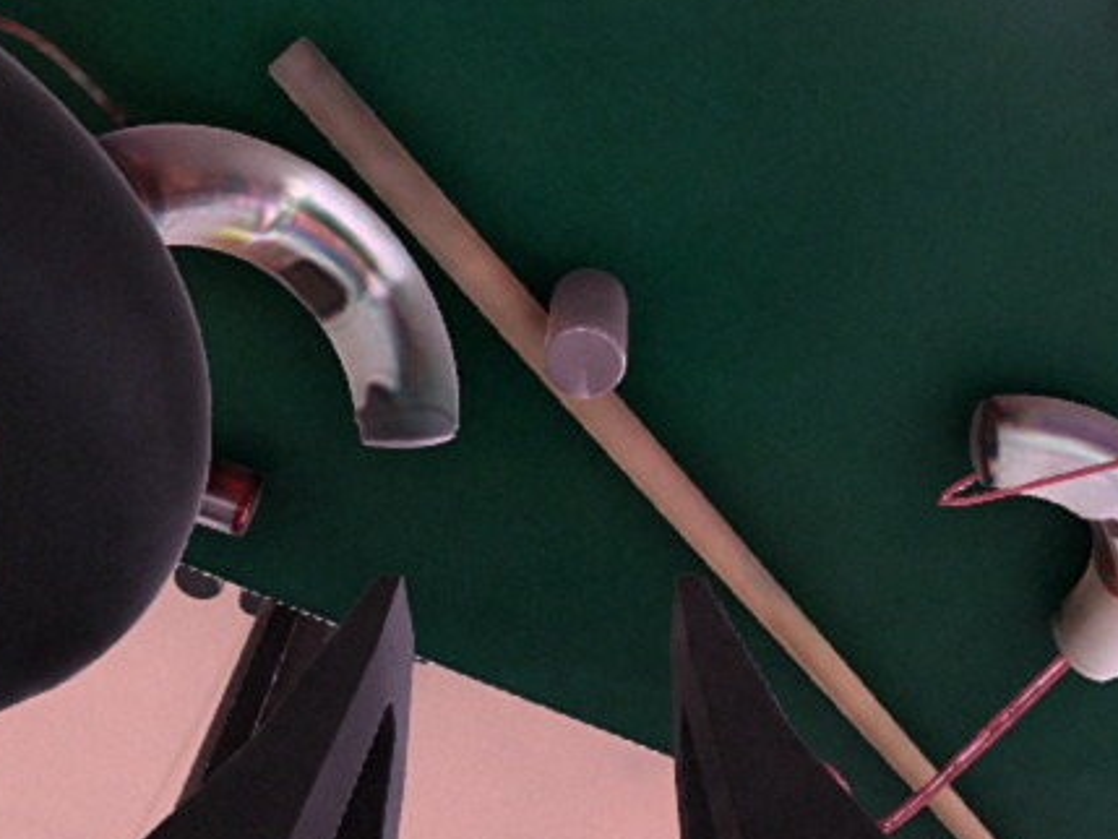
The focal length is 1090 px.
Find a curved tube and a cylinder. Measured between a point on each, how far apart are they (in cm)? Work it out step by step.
Curved tube: pixel (207, 173), depth ~ 12.8 cm
Cylinder: pixel (579, 319), depth ~ 14.0 cm
Offset across the image ~ 4.6 cm
Depth offset = 14.0 - 12.8 = 1.2 cm
Total distance = sqrt(offset across the image**2 + depth offset**2) = sqrt(4.6**2 + 1.2**2) = 4.8 cm
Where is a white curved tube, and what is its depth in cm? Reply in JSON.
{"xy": [1116, 587], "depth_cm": 16.8}
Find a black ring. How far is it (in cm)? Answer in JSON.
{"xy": [74, 426], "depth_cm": 8.2}
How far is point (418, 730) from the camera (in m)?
1.294
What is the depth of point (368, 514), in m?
0.181
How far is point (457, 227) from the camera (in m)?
0.146
